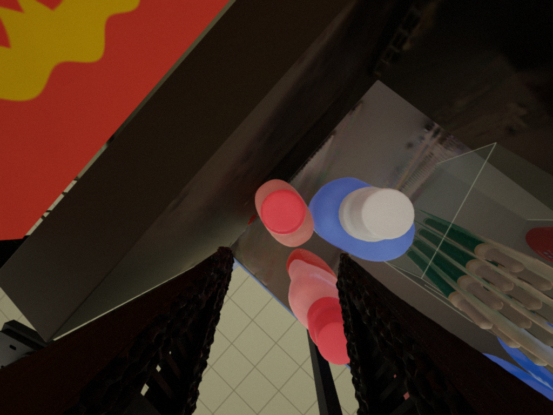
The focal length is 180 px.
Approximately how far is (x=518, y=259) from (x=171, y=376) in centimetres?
29.0

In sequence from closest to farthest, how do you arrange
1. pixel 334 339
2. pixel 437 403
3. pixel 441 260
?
pixel 437 403
pixel 334 339
pixel 441 260

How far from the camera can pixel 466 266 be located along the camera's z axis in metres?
0.194

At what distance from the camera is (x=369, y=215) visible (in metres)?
0.139

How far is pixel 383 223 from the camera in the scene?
138mm

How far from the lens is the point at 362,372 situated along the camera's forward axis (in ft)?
0.213

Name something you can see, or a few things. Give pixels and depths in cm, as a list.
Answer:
- pink detergent bottle [309, 273]: 17.6 cm
- blister card [527, 296]: 16.4 cm

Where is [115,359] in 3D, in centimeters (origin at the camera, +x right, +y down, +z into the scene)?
(-3.2, 3.0, 3.6)

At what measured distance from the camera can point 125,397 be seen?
0.122 feet

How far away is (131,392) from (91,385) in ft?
0.036

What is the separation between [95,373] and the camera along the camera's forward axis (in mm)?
32

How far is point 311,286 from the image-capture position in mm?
154

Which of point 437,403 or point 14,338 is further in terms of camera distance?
point 14,338

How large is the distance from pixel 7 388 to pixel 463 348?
0.088 m

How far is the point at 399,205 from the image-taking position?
0.451 feet

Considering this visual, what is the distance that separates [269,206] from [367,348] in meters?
0.088

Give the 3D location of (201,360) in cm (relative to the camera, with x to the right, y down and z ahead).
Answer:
(-3.0, 6.1, 7.1)

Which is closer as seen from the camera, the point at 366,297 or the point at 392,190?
the point at 366,297
